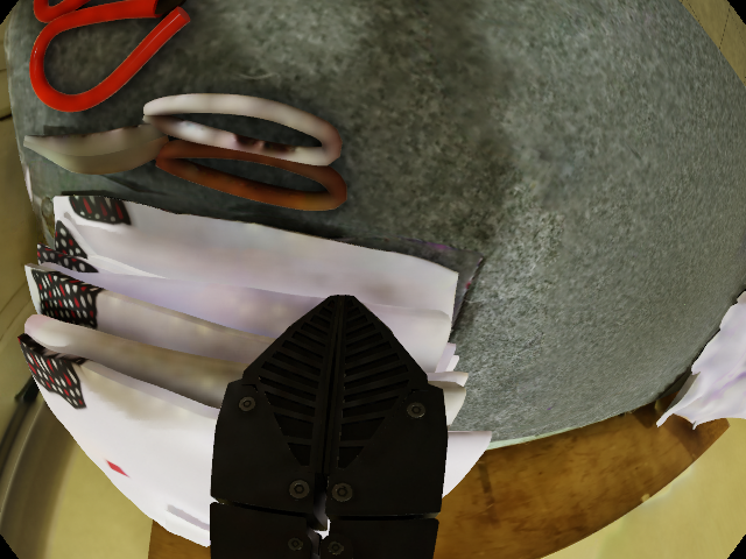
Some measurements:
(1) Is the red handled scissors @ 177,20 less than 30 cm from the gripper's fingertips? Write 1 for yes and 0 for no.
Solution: 1
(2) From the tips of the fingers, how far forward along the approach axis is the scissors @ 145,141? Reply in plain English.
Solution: Projected onto the approach axis, the distance from the fingertips to the scissors @ 145,141 comes to 3.3 cm.
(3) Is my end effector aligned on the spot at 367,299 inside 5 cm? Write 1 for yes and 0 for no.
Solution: 1
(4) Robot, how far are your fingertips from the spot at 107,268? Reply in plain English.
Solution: Measured from the fingertips, the spot at 107,268 is 13.6 cm away.
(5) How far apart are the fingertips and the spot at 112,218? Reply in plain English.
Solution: Right now, the spot at 112,218 is 14.4 cm from the gripper tips.
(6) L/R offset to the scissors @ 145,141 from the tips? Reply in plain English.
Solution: Taken left-right from the claw, the scissors @ 145,141 is located 9.1 cm to the left.
